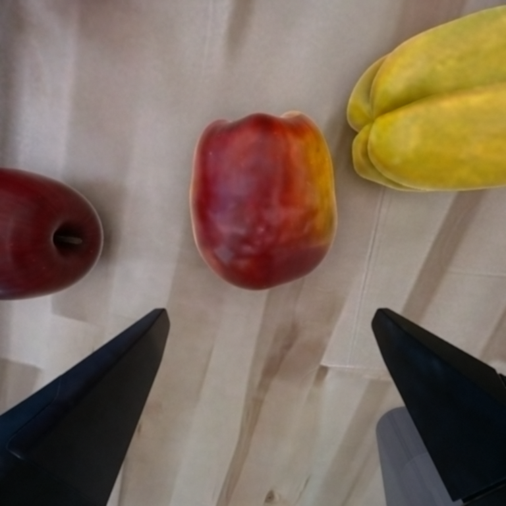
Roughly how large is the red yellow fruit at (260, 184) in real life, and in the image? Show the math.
Real size ~ 7.6 cm
Edge pixels: (254, 113), (270, 288)
Size in pixels = sqrt((270 - 254)**2 + (288 - 113)**2) = 176 px
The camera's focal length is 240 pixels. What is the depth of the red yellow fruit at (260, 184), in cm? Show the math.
Depth = focal length * real size / size in pixels = 240 * 7.6 / 176 = 10.4 cm
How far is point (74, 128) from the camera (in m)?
0.16
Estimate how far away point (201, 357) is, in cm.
19.7
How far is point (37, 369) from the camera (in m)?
0.20
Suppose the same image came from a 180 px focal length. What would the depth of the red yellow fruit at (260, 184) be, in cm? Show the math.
Depth = focal length * real size / size in pixels = 180 * 7.6 / 176 = 7.8 cm
